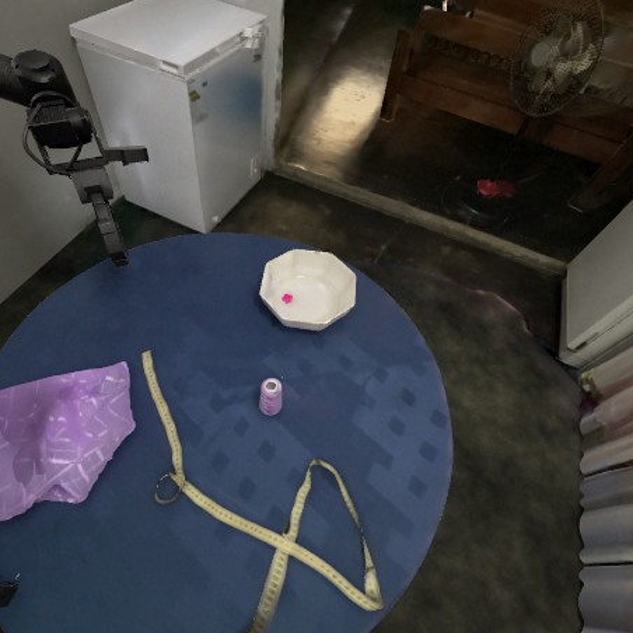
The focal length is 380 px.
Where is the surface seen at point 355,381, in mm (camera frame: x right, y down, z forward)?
(87, 152, 882)

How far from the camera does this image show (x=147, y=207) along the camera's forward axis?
6.996 feet

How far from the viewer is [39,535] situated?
0.632 metres

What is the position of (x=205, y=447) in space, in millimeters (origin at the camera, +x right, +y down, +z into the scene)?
(-225, 265, 754)

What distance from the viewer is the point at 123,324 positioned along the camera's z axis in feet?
2.930

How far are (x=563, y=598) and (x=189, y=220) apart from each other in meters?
2.260

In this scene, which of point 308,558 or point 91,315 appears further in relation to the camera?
point 91,315

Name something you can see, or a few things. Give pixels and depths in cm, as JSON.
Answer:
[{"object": "white octagonal bowl", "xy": [293, 272], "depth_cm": 102.1}, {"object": "yellow measuring tape", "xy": [269, 598], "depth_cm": 62.3}, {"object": "chest freezer lid", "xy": [188, 41], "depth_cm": 157.3}, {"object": "purple fabric", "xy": [4, 441], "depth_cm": 69.5}, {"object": "lilac thread spool", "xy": [272, 394], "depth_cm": 73.0}]

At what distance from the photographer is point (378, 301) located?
40.48 inches

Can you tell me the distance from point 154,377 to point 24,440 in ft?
0.840

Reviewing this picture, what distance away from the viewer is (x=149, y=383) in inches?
32.11

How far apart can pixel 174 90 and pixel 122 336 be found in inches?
45.59

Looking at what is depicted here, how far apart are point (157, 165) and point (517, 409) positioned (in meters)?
2.023

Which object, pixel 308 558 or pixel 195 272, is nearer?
pixel 308 558

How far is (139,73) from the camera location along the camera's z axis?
155.2cm

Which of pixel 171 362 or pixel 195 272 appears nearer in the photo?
pixel 171 362

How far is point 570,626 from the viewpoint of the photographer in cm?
127.8

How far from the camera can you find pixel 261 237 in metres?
1.113
